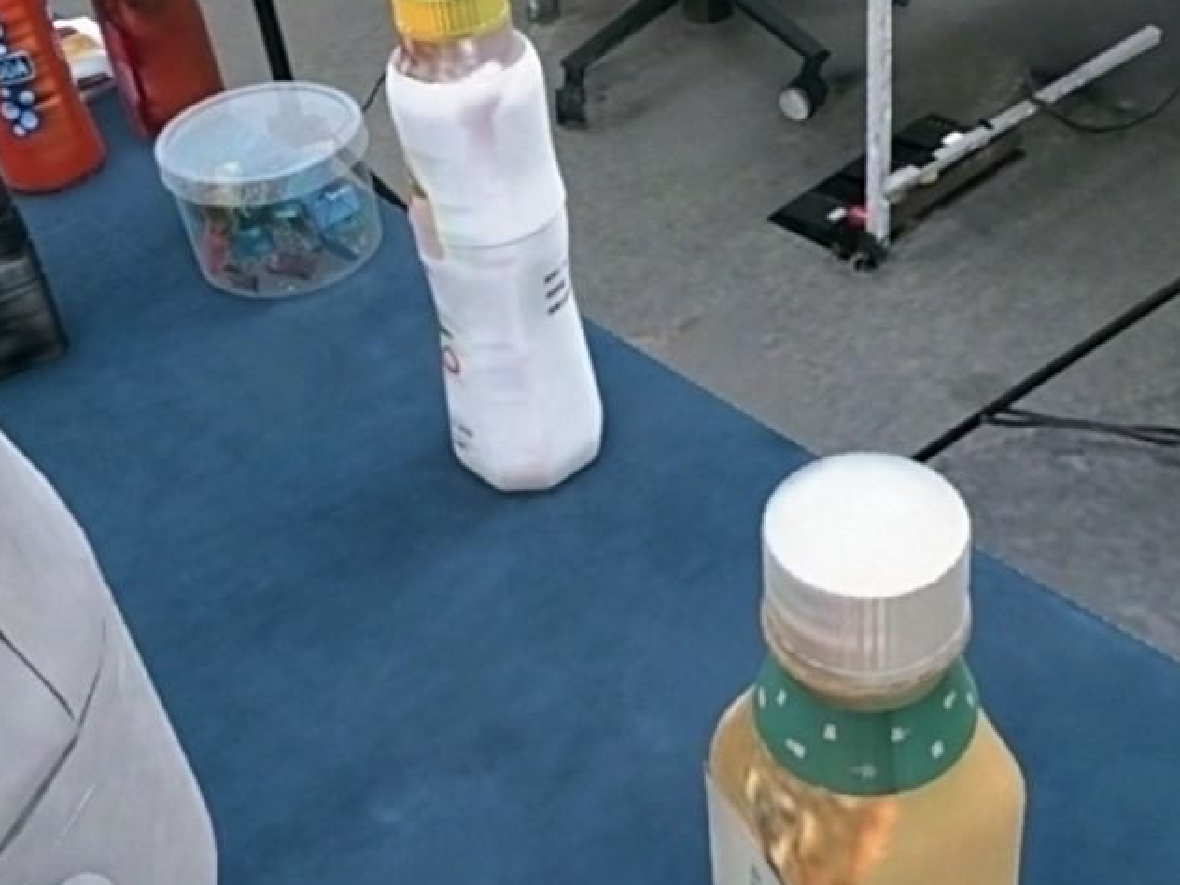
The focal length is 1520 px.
What's the grasp width for the white drink bottle at (x=478, y=252)? Measure in centimeters. Approx. 5.5 centimetres.
In this picture, how far from the camera is the clear tub at (x=337, y=223)? Measure in centimeters. Approx. 75.7 centimetres.
Can you tell how far the white drink bottle at (x=478, y=252) is from the camera? Measure in centimeters. Approx. 57.0 centimetres.
